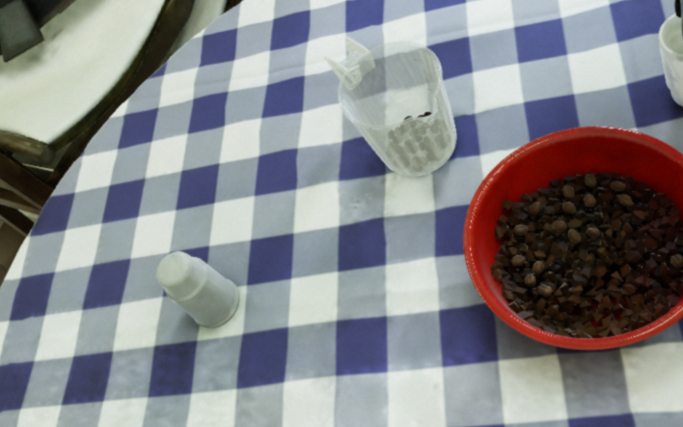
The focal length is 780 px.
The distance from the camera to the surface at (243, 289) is 64.9 cm.
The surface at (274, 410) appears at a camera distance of 58.5 cm.
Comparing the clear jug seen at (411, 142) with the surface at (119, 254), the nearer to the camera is the clear jug seen at (411, 142).
